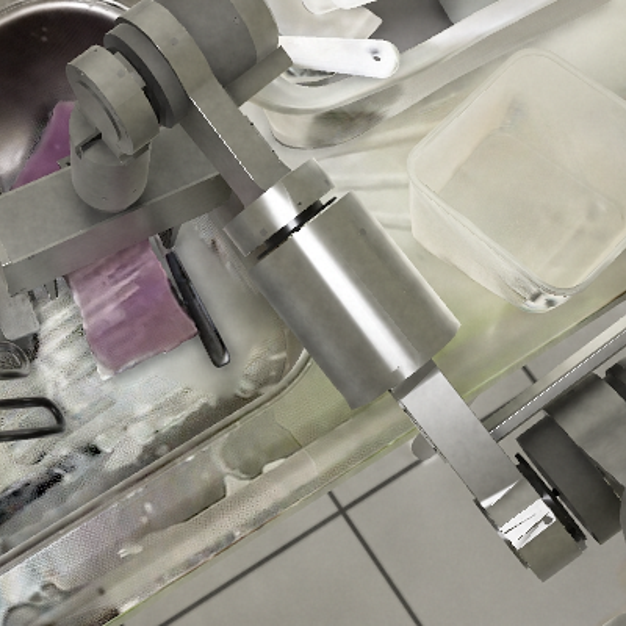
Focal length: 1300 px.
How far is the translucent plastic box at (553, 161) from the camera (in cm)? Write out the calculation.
Physical span ≈ 14.8 cm
Endpoints: (453, 267), (616, 95)
Span in the image = √((616 - 453)² + (267 - 95)²) = 237 px
Distance from the camera = focal length · physical span / span in the image = 1300 · 14.8 / 237 = 81.2 cm
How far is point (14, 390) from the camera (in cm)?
99.2
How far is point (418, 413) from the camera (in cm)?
66.6
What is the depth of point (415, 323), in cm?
65.6
